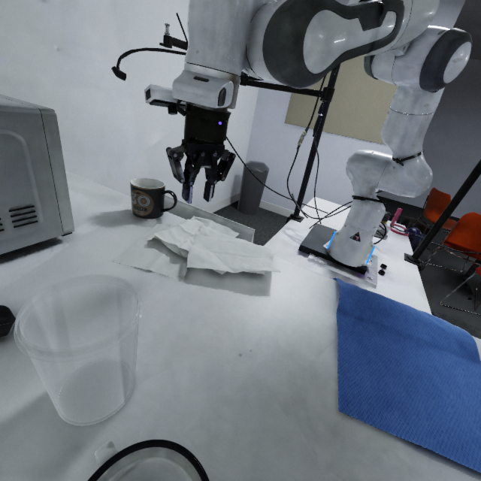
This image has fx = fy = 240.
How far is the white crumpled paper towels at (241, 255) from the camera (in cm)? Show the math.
Physical span ≈ 19.4 cm
Edges: (189, 250), (272, 259)
Apparent span = √((272 − 189)² + (259 − 250)²) = 83 px
Distance from the camera = focal length × physical span / apparent span = 240 × 19.4 / 83 = 56.1 cm
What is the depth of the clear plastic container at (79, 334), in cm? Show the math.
Physical span ≈ 14.8 cm
Edges: (56, 282), (127, 399)
Apparent span = √((127 − 56)² + (399 − 282)²) = 137 px
Distance from the camera = focal length × physical span / apparent span = 240 × 14.8 / 137 = 25.9 cm
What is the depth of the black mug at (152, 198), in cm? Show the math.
Physical span ≈ 12.3 cm
Edges: (130, 198), (177, 198)
Apparent span = 177 − 130 = 47 px
Distance from the camera = focal length × physical span / apparent span = 240 × 12.3 / 47 = 62.8 cm
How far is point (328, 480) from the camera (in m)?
0.25
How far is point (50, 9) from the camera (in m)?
1.08
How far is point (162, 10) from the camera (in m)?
1.55
